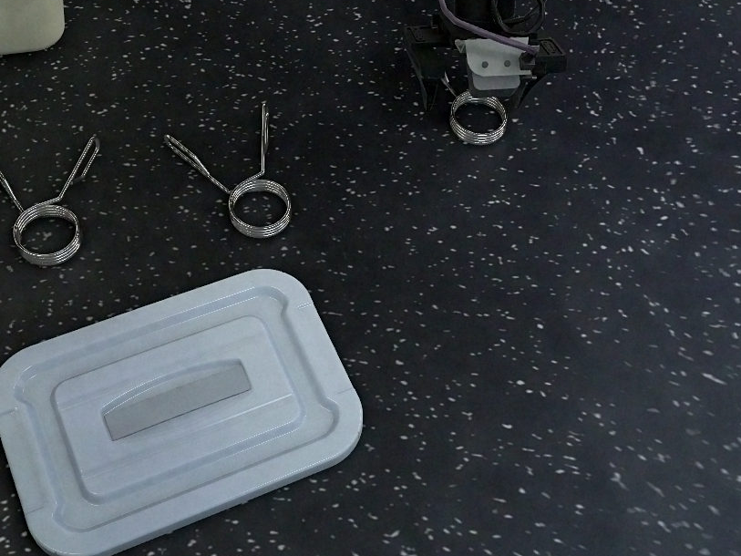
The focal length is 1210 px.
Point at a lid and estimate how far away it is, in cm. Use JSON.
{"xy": [203, 368], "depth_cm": 104.6}
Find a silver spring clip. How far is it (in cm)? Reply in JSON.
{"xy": [485, 138], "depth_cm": 120.9}
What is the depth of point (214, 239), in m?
1.132
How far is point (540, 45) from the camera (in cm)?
114.8
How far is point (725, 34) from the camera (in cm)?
133.4
